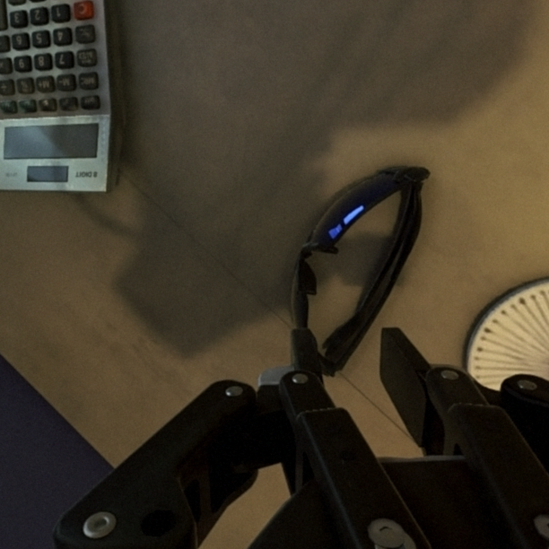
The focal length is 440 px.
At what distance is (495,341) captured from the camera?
0.250 meters

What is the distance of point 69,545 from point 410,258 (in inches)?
8.93

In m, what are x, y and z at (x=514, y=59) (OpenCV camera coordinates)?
(0.118, -0.106, 0.219)

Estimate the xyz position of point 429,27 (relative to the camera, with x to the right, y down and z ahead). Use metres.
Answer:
(0.079, -0.127, 0.227)

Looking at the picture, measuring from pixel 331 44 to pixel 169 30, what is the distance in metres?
0.103

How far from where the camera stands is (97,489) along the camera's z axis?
82 millimetres

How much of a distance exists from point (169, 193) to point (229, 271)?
6.7 centimetres

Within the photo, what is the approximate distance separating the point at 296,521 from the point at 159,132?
0.267 metres

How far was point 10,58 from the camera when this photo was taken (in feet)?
0.971

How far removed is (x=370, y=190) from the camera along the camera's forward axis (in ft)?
0.761

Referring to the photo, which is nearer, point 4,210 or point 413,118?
point 413,118

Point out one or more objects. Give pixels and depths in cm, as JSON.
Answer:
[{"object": "grey calculator", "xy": [38, 24], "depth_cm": 28.3}, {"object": "black sunglasses", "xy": [394, 176], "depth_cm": 23.0}]

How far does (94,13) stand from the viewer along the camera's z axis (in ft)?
0.888

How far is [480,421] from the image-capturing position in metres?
0.095

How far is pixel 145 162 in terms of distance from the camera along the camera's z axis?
301 millimetres

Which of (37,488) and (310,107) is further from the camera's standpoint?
(37,488)

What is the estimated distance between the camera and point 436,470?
0.296ft

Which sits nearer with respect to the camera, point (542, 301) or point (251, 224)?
point (542, 301)
